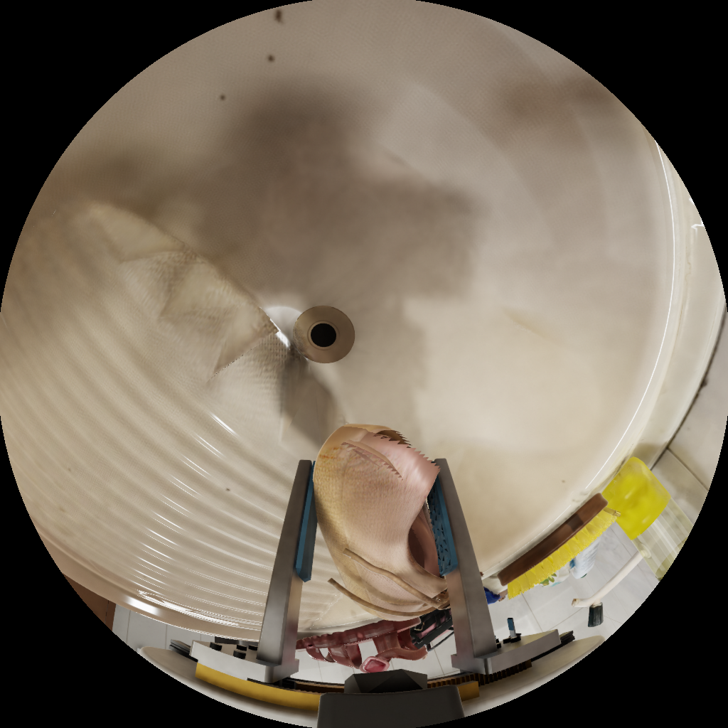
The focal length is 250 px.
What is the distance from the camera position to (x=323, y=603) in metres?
0.181

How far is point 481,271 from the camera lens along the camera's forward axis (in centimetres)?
15.5

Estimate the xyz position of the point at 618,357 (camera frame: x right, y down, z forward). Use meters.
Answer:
(0.155, -0.004, 0.098)

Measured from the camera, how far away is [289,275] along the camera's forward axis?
0.182 metres

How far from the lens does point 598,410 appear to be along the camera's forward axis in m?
0.116

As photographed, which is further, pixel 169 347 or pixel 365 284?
pixel 365 284

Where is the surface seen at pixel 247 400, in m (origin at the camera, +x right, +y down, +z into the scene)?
(-0.072, 0.023, 0.145)

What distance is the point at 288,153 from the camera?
0.360ft

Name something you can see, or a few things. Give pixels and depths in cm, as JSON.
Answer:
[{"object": "yellow scrub brush", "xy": [541, 567], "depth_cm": 12.4}, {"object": "red jelly sandal", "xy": [392, 636], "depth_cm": 15.0}]

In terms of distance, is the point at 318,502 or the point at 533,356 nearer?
the point at 318,502

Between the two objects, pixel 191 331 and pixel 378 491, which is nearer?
pixel 378 491

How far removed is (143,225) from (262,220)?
8.6 centimetres

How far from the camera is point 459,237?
14.5cm

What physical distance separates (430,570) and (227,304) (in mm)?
223

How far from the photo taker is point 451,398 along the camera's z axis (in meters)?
0.212

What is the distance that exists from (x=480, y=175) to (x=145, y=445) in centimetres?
24.0

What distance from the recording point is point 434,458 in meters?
0.221

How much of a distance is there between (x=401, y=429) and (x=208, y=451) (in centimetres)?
16.8
